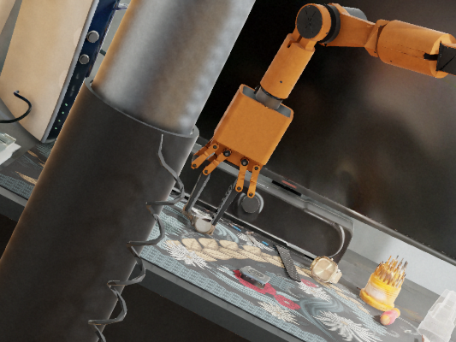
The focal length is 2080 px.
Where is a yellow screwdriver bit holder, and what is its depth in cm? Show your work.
Location: (383, 282)
Edges: (372, 306), (402, 260)
Span in the image = √((402 - 372)² + (306 - 260)²) = 55 px
Actual span ≈ 8.6 cm
Depth = focal length · actual span / span in the image = 2080 · 8.6 / 55 = 325.2 cm
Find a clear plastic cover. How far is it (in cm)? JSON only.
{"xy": [431, 327], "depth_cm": 311.0}
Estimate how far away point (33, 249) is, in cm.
256.9
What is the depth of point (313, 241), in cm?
321.5
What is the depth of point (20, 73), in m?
3.21
